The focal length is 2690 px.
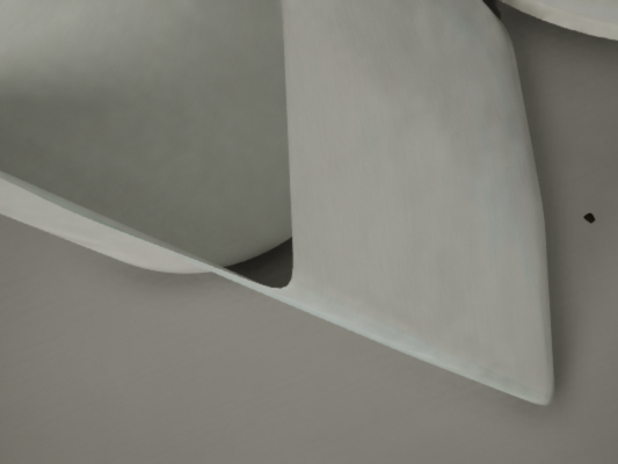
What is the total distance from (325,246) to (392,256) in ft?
0.190

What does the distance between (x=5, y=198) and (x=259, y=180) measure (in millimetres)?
93

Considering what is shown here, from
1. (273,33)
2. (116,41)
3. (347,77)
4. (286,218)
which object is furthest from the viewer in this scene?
(286,218)

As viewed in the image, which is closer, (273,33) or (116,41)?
(116,41)

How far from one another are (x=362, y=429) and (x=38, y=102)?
0.220m

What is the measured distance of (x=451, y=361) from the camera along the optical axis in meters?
0.636

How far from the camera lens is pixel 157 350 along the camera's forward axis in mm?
795

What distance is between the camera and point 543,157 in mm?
773

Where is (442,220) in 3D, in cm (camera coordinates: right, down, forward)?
(3.1, -0.3, 63.1)

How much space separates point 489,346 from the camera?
0.674 metres

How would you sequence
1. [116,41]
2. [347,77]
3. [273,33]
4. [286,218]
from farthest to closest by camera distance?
[286,218] → [273,33] → [116,41] → [347,77]

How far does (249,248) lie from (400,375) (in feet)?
0.186

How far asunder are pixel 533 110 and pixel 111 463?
16.1 cm

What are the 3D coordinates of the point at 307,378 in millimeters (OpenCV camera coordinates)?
(0, 43, 782)

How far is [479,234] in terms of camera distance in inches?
26.51

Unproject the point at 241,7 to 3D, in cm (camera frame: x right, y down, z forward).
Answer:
(-1.6, -5.5, 65.6)

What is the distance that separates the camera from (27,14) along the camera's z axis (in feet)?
1.801

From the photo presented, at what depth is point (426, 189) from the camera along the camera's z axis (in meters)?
0.616

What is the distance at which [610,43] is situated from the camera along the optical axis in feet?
2.533

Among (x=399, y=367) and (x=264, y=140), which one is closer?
(x=264, y=140)

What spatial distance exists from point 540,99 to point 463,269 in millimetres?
137

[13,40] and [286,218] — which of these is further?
[286,218]

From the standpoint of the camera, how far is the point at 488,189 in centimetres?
69.0
